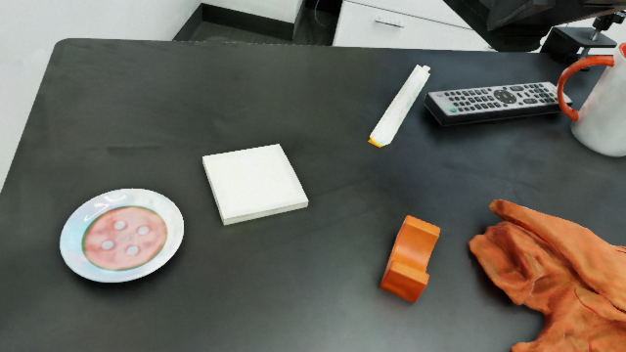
Distance of the white red mug at (x=599, y=129) relative to the orange block at (x=408, y=249)? Tell me briefly. -> Roughly 323 millimeters in a straight line.
How far does the small white red dish at (x=107, y=242) lie from the point of view of this shot? Tell me briefly. -> I'd estimate 330 millimeters.
Tell me how far into the scene the orange block at (x=408, y=249) sits, measured from the camera. Tell me briefly. -> That's 358 millimeters.
Which is the far one, the surface at (x=513, y=262) or the long white strip at (x=386, y=132)? Tell me briefly. -> That would be the long white strip at (x=386, y=132).
Can you tell how far the silver black remote at (x=545, y=100) is from the camera? Tell me briefly. -> That's 551 millimeters.
which is deeper the white red mug at (x=599, y=129) or the white notepad at (x=261, y=175)
Tell me briefly. -> The white red mug is deeper.
